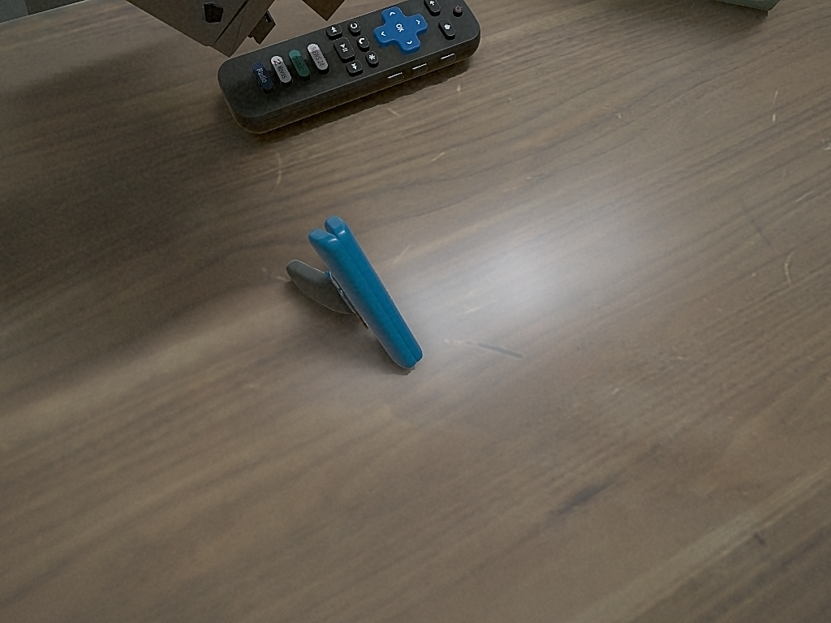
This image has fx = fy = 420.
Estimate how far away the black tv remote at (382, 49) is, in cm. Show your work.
Physical span ≈ 13.9 cm
Opposite edges: (226, 102), (476, 19)
Span in pixels = √((476 - 226)² + (102 - 19)²) = 263 px
Depth = focal length × physical span / span in pixels = 420 × 13.9 / 263 = 22.2 cm
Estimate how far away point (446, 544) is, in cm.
17.5
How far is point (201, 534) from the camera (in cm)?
17.0
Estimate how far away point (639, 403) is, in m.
0.195
